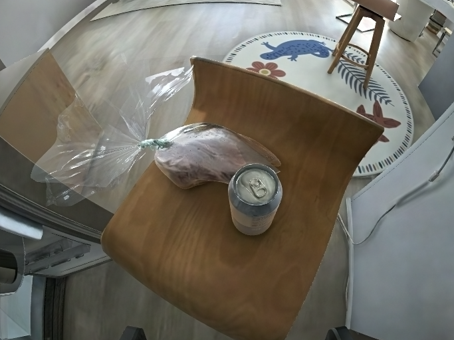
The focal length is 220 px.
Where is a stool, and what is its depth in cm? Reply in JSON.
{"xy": [371, 6], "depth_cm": 79.5}
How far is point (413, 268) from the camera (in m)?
0.445
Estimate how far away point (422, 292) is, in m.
0.376
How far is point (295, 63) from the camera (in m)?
1.410
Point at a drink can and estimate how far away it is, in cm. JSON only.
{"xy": [246, 206], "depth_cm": 23.7}
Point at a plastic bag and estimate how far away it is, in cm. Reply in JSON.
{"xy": [186, 155], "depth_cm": 29.7}
